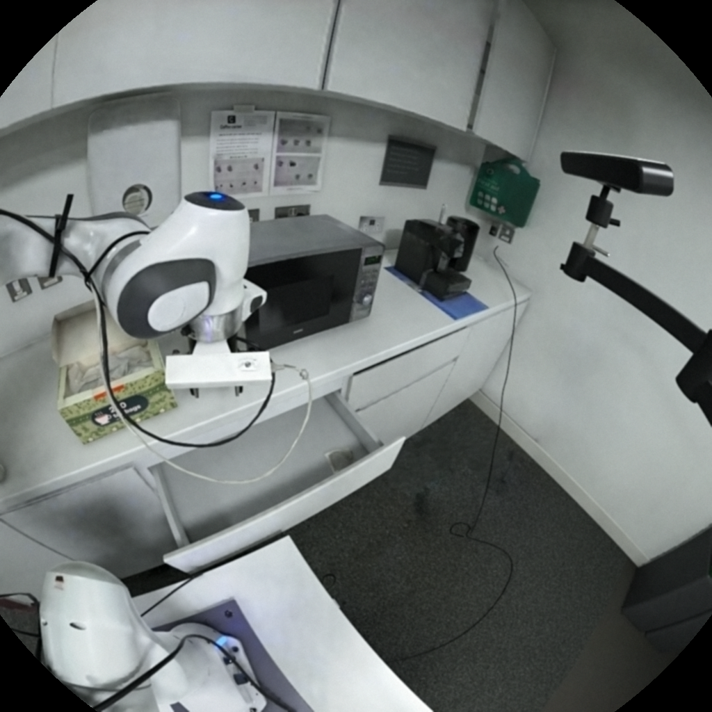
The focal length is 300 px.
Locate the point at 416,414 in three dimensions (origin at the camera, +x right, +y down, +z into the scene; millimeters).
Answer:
(287, 277, 1393)

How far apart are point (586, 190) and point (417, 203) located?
0.86 m

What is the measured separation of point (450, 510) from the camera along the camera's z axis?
1387mm

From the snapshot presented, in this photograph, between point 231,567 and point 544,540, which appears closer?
point 231,567

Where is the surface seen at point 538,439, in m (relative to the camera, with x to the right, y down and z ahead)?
(1.164, 0.534, 1.643)

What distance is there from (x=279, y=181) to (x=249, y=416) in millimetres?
764

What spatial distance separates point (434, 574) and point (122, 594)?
4.482 feet

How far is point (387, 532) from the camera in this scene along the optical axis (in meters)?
1.27

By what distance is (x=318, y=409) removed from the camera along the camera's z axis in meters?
0.89

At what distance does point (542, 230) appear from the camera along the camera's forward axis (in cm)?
126.9

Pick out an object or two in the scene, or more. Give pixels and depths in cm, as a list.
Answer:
- drawer (357,384): 86.4 cm
- wall cupboard door (524,88): 79.1 cm
- coffee machine (420,252): 112.0 cm

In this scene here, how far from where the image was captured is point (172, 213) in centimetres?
23.8

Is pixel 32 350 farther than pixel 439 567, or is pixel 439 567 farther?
pixel 439 567

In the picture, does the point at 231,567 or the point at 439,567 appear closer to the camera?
the point at 231,567

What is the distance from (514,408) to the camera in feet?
5.73

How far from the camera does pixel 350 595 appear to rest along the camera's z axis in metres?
1.01

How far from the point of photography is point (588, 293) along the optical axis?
1.18 meters

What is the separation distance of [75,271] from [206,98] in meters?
0.73
